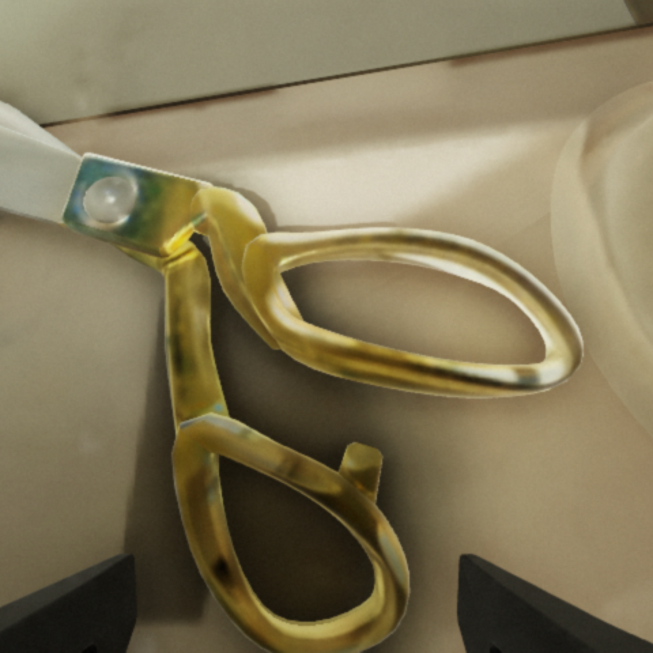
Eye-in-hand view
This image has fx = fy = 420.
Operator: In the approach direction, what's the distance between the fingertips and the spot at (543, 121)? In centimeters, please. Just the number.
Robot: 6.3
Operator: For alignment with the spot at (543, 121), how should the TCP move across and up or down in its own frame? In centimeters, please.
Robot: right: 7.6 / up: 10.8
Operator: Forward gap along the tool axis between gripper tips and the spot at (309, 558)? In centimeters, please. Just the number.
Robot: 1.7
